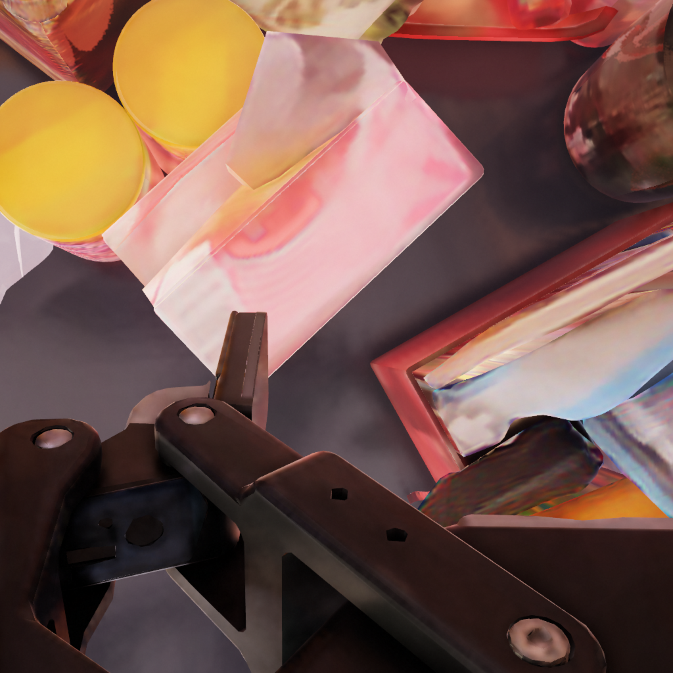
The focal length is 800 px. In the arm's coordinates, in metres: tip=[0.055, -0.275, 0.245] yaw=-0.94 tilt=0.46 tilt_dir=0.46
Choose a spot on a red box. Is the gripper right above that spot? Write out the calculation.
Red box: at (601, 248)
Going straight down, the gripper lands at: (342, 337)
Offset right in the image: about 0.110 m
Offset up in the image: about 0.044 m
Image right, in the arm's axes = (cos(yaw), sin(yaw)) = (cos(-0.94), sin(-0.94)) = (0.590, -0.808)
Image up, in the arm's axes = (-sin(yaw), cos(yaw)) = (0.808, 0.590)
Move = offset right * image right + offset up * image up = 0.110 * (0.590, -0.808) + 0.044 * (0.808, 0.590) = (0.100, -0.063) m
Goal = tip + move = (0.055, -0.275) + (0.100, -0.063) = (0.155, -0.338) m
Length of the move = sqrt(0.100^2 + (-0.063)^2) = 0.118 m
Lined up (within 0.02 m)? 0.118 >= 0.02, so no
